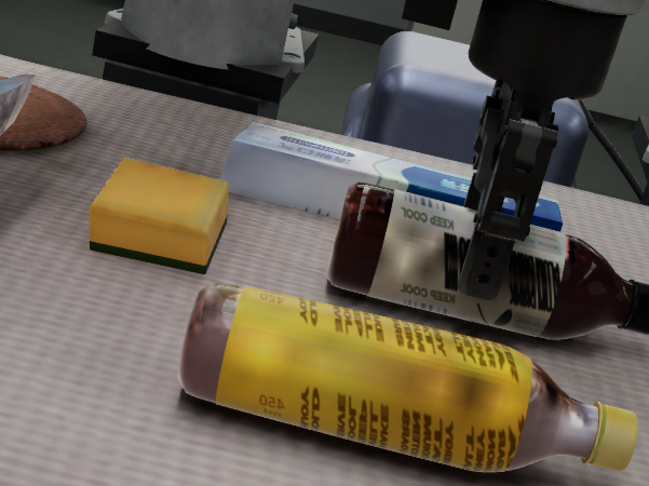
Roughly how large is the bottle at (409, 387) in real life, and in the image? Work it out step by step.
Real size: about 18.8 cm
Endpoints: (185, 332), (596, 434)
Size in the image = sqrt((596 - 185)^2 + (434 - 332)^2) = 423 px
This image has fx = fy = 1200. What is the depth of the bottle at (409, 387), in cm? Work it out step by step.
Depth = focal length * real size / size in the image = 1200 * 18.8 / 423 = 53.3 cm
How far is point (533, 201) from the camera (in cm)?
60.9
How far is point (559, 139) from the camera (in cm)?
113.1
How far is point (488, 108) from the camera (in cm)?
65.4
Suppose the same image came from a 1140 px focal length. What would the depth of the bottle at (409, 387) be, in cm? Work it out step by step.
Depth = focal length * real size / size in the image = 1140 * 18.8 / 423 = 50.7 cm
